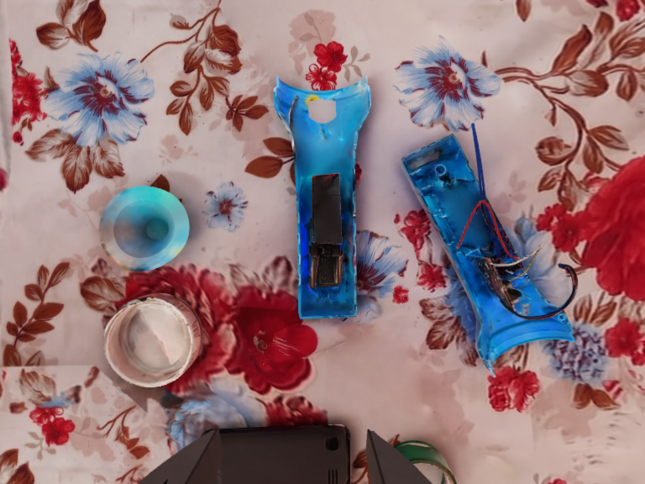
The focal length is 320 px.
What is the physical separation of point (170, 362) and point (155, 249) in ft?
0.273

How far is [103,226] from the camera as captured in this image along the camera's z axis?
0.200 meters

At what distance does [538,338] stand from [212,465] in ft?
0.736

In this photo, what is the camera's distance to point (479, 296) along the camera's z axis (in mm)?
220

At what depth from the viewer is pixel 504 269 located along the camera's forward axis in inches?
7.96

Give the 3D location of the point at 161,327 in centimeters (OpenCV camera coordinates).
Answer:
(-11.5, 6.1, 22.5)

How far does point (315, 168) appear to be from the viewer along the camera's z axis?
0.721 feet

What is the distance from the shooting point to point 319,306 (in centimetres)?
22.7

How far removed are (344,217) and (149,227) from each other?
13.6 centimetres

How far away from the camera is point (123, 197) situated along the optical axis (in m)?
0.199

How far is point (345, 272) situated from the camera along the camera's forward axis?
0.734 feet

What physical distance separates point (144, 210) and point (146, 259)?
3.3cm

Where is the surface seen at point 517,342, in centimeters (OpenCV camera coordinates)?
(13.9, 7.2, 22.5)

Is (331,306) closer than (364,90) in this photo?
No

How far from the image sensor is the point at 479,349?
7.98 inches
